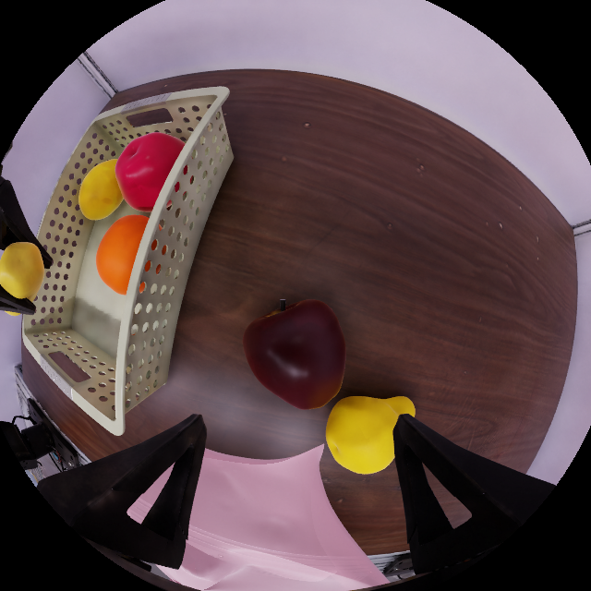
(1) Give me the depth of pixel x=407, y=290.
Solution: About 7.6in.
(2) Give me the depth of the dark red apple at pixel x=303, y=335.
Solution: About 4.8in.
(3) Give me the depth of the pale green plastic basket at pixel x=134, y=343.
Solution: About 5.0in.
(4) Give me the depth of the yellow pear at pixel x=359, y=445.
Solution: About 4.8in.
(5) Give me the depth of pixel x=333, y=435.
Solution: About 5.5in.
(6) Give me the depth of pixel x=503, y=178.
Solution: About 7.9in.
